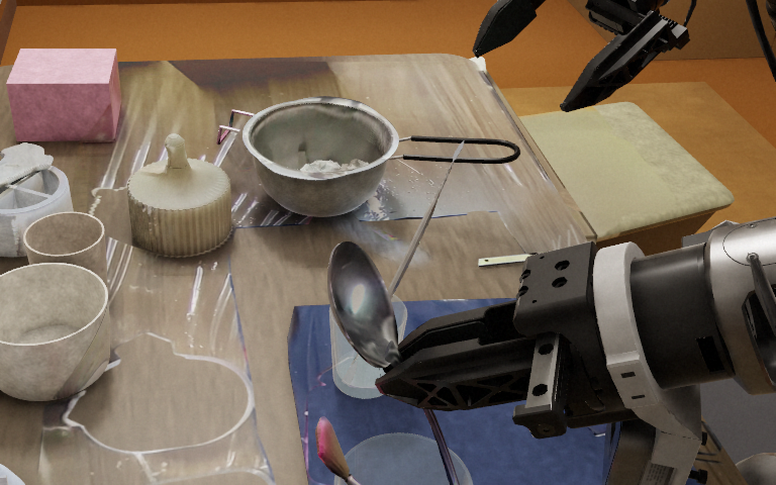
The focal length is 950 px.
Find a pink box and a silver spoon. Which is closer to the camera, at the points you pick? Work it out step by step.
Pink box: at (46, 106), depth ≈ 87.5 cm
Silver spoon: at (365, 291), depth ≈ 39.0 cm
Comparison: 39.0 < 87.5
Closer to the camera: silver spoon
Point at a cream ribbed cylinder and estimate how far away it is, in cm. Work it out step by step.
Pixel: (185, 209)
Edge pixels: (139, 169), (220, 242)
Size in pixels = √((220 - 139)² + (242 - 169)²) = 109 px
Physical size ≈ 9.0 cm
Depth = focal length · physical size / size in pixels = 950 · 9.0 / 109 = 78.4 cm
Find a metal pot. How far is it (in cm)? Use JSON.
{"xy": [275, 129], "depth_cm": 85.4}
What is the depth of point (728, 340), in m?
0.315
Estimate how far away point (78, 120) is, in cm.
88.8
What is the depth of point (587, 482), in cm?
59.4
